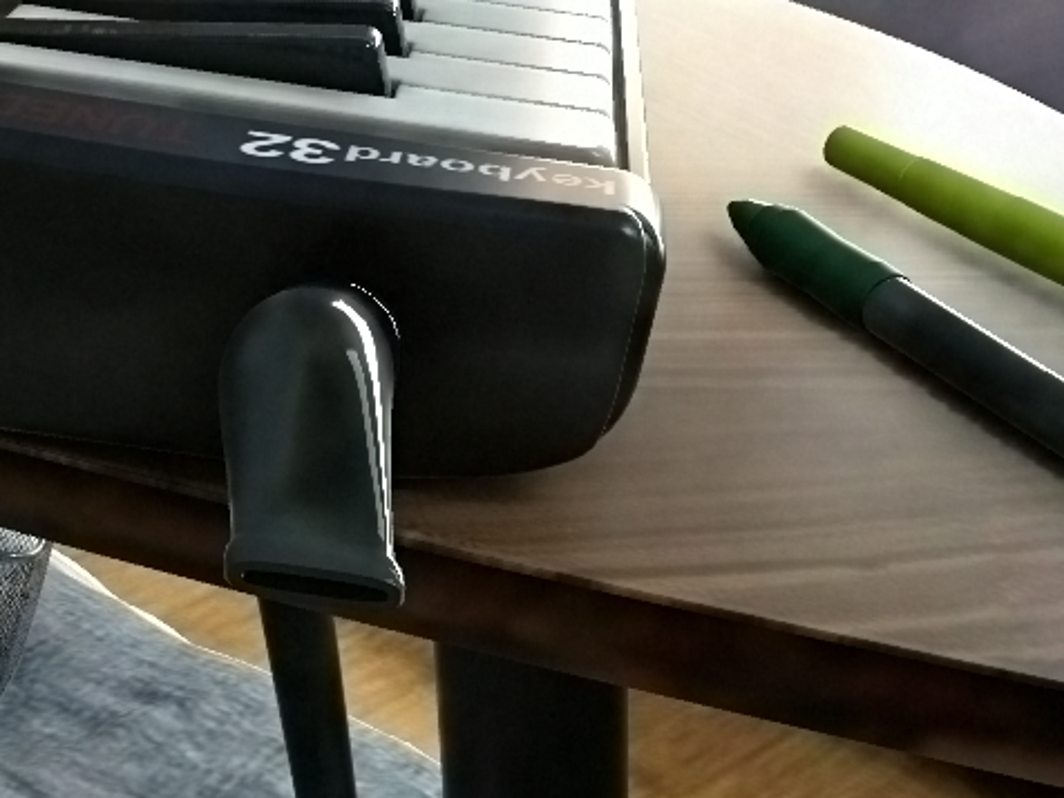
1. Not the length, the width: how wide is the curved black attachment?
about 0.016 metres
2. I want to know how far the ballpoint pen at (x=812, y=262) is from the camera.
about 0.317 metres
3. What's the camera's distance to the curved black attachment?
about 0.187 metres
